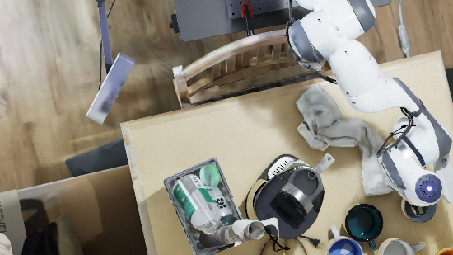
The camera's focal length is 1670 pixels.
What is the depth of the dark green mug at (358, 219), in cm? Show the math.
Actual size ~ 11.5 cm
Endpoints: (345, 212), (380, 232)
Size in the image = sqrt((380 - 345)**2 + (232 - 212)**2) = 40 px
Distance = focal length * actual size / size in the image = 1670 * 11.5 / 40 = 480.1 cm
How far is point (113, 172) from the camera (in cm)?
488.7
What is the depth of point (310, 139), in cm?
454.1
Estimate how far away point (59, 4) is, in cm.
537.9
